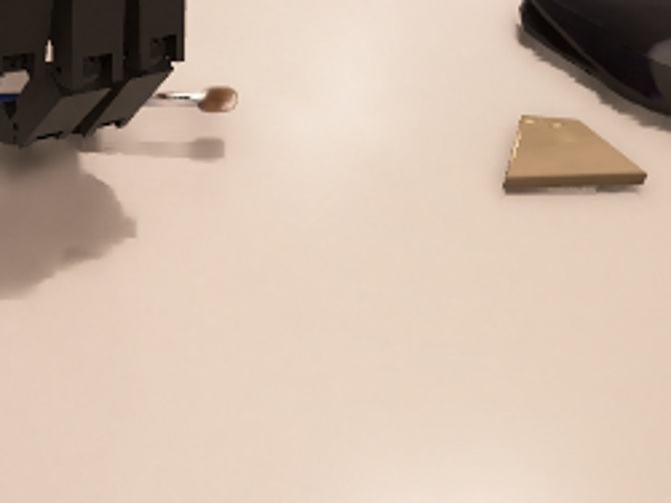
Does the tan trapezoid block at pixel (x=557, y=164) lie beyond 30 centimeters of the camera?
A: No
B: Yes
B
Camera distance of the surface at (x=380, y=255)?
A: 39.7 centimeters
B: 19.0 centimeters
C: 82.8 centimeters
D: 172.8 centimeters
A
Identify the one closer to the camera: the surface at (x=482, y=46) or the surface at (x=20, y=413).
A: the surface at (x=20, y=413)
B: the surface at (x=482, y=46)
A
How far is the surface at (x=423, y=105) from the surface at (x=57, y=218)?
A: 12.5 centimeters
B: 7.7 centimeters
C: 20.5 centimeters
C
